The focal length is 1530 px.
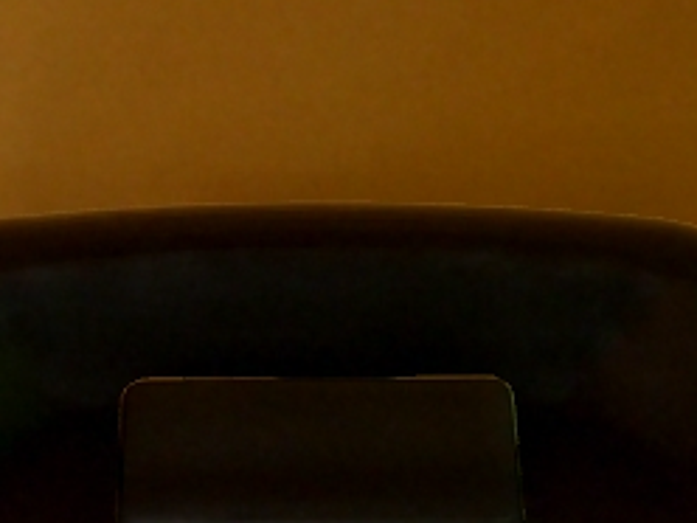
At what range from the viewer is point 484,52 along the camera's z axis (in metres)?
0.127

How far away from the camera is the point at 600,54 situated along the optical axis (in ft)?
0.417

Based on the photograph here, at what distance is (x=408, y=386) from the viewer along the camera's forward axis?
64 mm

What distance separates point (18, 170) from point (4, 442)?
5.9 centimetres

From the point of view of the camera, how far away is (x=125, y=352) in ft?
0.218

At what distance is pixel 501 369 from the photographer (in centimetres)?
6.7

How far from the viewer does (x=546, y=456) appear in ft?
0.215

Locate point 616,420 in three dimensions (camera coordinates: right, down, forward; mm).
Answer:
(11, 7, 66)

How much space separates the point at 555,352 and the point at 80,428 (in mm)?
21

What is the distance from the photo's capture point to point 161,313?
66mm

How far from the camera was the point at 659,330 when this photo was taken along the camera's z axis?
2.61 inches

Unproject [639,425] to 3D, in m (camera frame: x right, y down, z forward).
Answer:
(0.012, 0.007, 0.066)

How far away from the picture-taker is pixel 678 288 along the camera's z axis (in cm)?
6.7

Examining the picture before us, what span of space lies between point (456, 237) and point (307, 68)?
0.060 metres

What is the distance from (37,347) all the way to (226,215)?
0.010 meters

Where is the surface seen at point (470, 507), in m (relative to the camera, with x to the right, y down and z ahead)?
(0.005, 0.010, 0.061)
